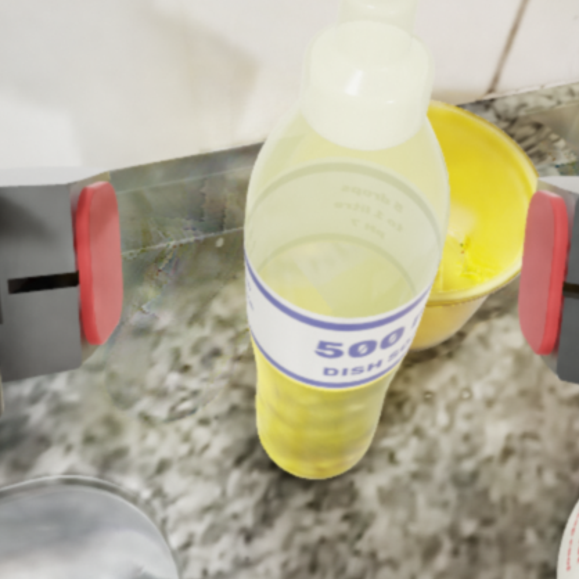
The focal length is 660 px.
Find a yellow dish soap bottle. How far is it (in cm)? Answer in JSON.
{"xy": [351, 230], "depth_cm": 15.2}
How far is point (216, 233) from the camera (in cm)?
38.6
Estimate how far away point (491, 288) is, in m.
0.279
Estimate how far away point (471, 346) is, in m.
0.355
